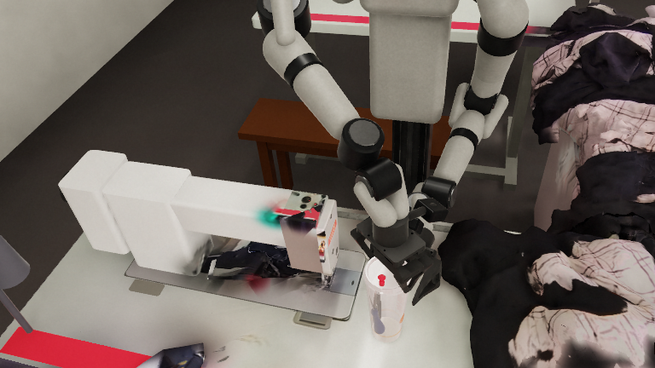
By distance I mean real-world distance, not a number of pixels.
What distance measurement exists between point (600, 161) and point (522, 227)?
38.57 inches

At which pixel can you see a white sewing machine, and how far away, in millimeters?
(181, 230), 1097 millimeters

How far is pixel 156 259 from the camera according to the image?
1.185 metres

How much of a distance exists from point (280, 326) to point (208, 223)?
0.250 m

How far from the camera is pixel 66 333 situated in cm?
110.7

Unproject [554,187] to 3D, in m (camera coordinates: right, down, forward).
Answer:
(0.772, 0.013, 1.844)

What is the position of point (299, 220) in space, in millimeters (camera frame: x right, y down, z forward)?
(-50, 66, 982)

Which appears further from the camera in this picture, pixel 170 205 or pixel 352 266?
pixel 352 266

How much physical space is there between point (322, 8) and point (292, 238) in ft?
4.527

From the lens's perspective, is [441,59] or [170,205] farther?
[441,59]

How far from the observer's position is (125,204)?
3.527 feet

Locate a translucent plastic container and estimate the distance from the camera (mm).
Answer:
[388, 325], 992 mm

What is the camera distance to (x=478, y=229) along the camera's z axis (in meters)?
1.114

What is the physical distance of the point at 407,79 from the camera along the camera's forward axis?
121.3 centimetres

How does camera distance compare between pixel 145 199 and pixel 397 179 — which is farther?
pixel 145 199

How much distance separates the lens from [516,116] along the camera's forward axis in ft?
7.625

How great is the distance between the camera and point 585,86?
142.2 cm

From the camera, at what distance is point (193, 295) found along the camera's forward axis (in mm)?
1155

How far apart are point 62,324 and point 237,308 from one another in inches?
14.30
